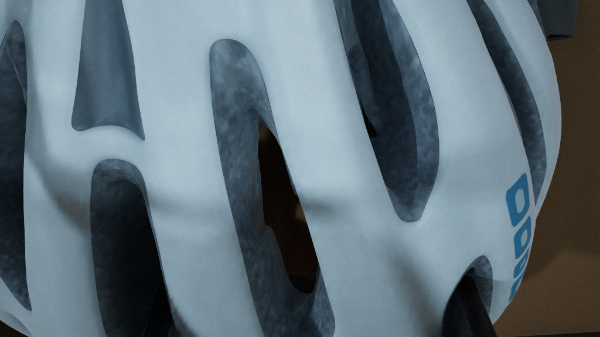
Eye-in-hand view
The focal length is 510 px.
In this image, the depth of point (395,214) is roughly 4.3 in.
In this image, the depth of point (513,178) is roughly 4.7 in.
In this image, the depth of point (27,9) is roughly 4.0 in.
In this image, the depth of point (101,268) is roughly 4.8 in.
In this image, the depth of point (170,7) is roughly 3.7 in.
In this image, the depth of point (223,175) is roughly 4.1 in.
